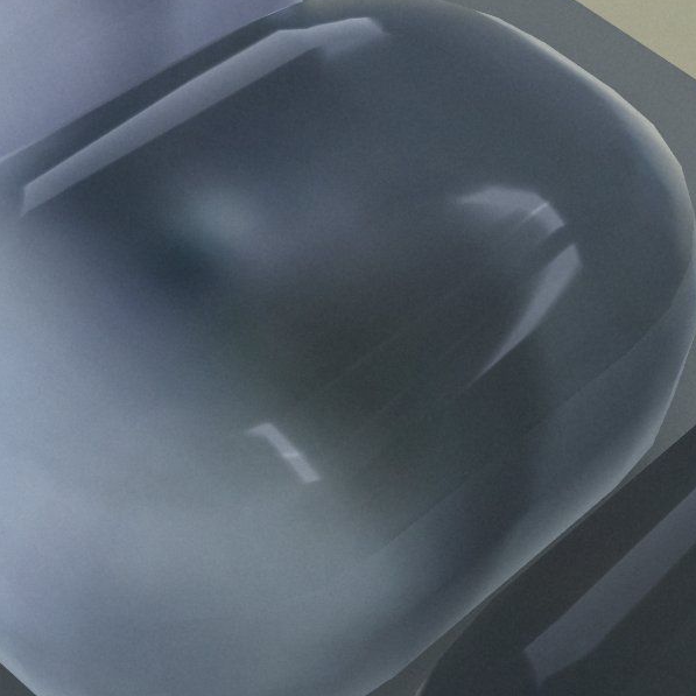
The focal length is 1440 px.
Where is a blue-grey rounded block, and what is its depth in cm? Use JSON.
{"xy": [349, 412], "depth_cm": 16.3}
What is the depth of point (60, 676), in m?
0.167
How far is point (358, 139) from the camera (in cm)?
18.9
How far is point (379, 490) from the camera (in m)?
0.163
